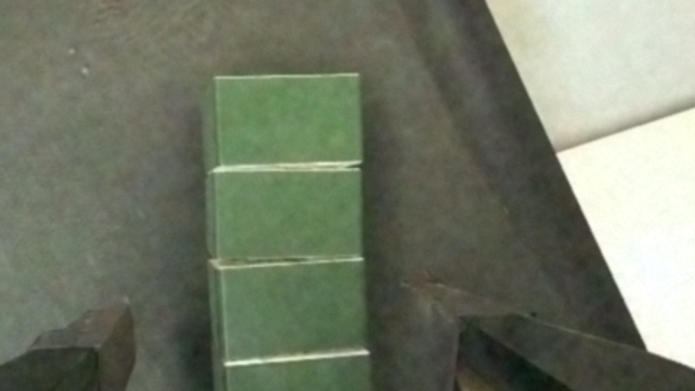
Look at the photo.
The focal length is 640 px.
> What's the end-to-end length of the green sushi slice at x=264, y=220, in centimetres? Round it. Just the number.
4
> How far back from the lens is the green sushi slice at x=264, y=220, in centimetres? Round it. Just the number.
15
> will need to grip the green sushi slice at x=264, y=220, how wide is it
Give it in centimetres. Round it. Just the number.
2
